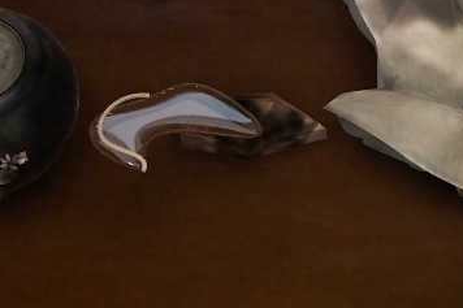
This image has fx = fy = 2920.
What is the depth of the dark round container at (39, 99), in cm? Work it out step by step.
True size ≈ 5.2 cm
Opposite edges: (39, 23), (39, 176)
Size in pixels = 176 − 23 = 153 px
Distance from the camera = focal length × true size ÷ size in pixels = 2920 × 5.2 ÷ 153 = 99.2 cm
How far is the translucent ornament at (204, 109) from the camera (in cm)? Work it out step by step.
True size ≈ 2.4 cm
Opposite edges: (201, 84), (210, 151)
Size in pixels = √((210 − 201)² + (151 − 84)²) = 68 px
Distance from the camera = focal length × true size ÷ size in pixels = 2920 × 2.4 ÷ 68 = 103.1 cm
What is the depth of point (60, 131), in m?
0.974
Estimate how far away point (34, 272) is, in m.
0.984
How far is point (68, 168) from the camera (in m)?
1.009
